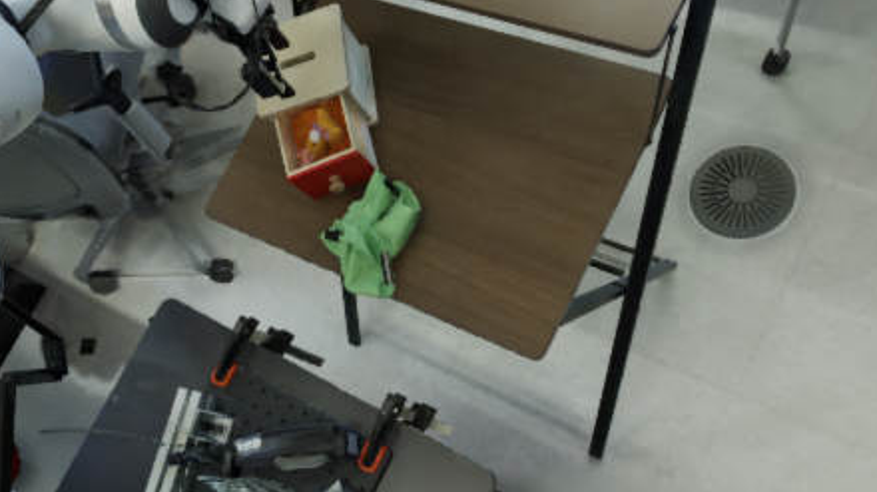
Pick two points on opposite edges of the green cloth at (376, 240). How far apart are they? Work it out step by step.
Actual span ~ 16.4 cm
Opposite edges: (345, 279), (414, 194)
Span in the image = sqrt((414 - 345)**2 + (279 - 194)**2) = 109 px
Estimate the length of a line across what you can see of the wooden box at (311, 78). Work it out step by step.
Actual span ~ 26.8 cm
Opposite edges: (291, 18), (348, 186)
Span in the image = sqrt((348 - 291)**2 + (186 - 18)**2) = 177 px
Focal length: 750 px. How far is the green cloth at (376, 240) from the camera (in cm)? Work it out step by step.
Depth = focal length * actual span / span in the image = 750 * 16.4 / 109 = 112.8 cm
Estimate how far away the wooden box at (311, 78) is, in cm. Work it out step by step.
Depth = focal length * actual span / span in the image = 750 * 26.8 / 177 = 113.6 cm
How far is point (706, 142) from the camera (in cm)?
176.3
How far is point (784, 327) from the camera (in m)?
1.609
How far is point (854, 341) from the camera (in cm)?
156.4
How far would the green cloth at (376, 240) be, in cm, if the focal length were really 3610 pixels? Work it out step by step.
Depth = focal length * actual span / span in the image = 3610 * 16.4 / 109 = 543.2 cm
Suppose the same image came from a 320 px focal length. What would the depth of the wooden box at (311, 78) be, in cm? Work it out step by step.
Depth = focal length * actual span / span in the image = 320 * 26.8 / 177 = 48.5 cm
